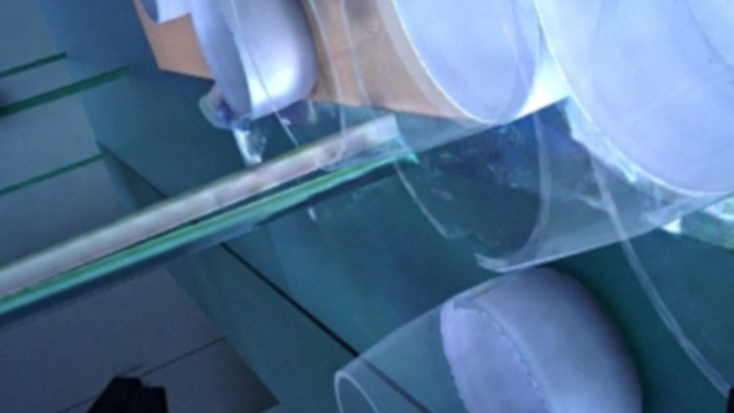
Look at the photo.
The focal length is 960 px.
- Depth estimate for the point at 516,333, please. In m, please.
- I'd estimate 0.639 m.
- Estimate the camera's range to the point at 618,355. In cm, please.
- Depth: 64.5 cm.
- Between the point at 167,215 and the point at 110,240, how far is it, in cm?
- Looks like 4.8 cm.
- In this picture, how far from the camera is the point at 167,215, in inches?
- 32.0 in, roughly.
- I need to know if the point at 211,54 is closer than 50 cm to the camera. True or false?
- False
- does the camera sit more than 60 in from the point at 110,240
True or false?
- False
